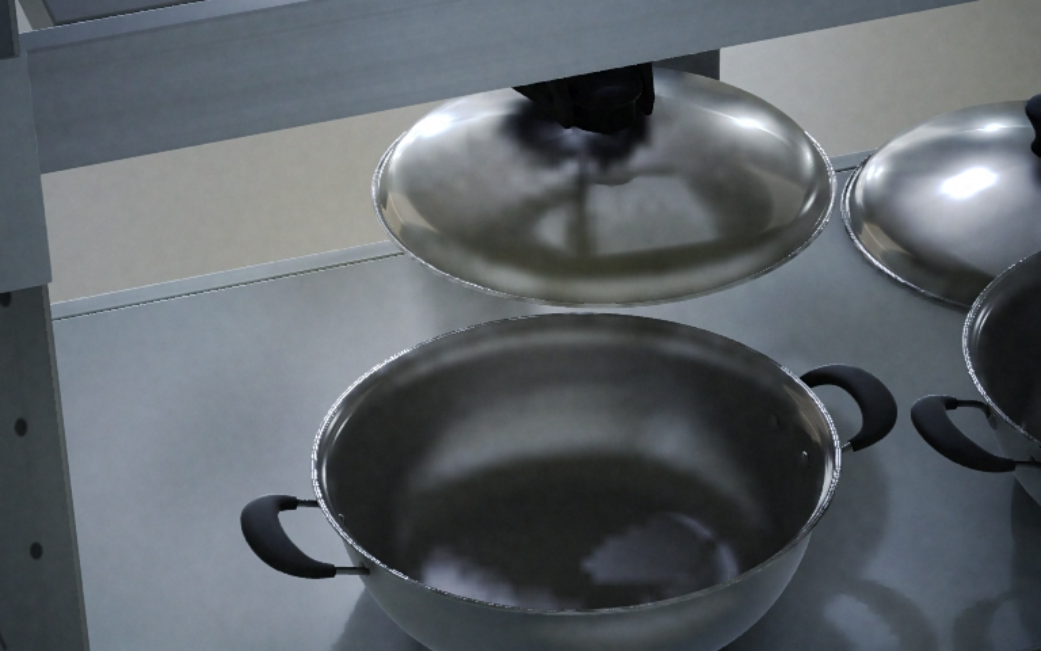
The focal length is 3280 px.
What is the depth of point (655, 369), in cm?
168.4
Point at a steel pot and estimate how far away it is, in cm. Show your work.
Position in the image: (484, 545)
Opposite edges: (312, 481), (839, 481)
Apparent size = 839 - 312 = 527 px
True size ~ 25.3 cm
Depth = focal length * true size / apparent size = 3280 * 25.3 / 527 = 157.5 cm
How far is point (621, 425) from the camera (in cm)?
169.6
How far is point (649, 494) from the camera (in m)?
1.677
